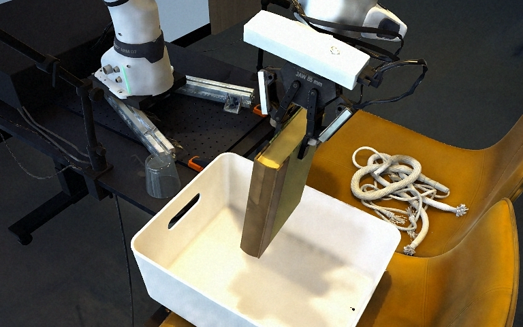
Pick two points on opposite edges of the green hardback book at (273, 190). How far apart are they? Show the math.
True size ≈ 23.4 cm
Endpoints: (254, 256), (297, 110)
Size in the image = √((297 − 254)² + (256 − 110)²) = 152 px
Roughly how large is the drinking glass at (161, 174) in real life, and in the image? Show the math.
True size ≈ 10.1 cm
Endpoints: (161, 151), (163, 198)
Size in the image = √((163 − 161)² + (198 − 151)²) = 47 px
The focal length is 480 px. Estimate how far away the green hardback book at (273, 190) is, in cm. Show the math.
Depth = focal length × true size / size in the image = 480 × 23.4 / 152 = 73.9 cm
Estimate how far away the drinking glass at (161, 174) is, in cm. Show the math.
Depth = focal length × true size / size in the image = 480 × 10.1 / 47 = 103.1 cm
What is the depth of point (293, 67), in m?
0.596
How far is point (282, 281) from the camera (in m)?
0.927
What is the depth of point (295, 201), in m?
0.791
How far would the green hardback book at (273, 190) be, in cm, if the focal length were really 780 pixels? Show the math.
Depth = focal length × true size / size in the image = 780 × 23.4 / 152 = 120.1 cm
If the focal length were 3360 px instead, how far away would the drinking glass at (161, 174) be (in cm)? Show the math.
Depth = focal length × true size / size in the image = 3360 × 10.1 / 47 = 722.0 cm
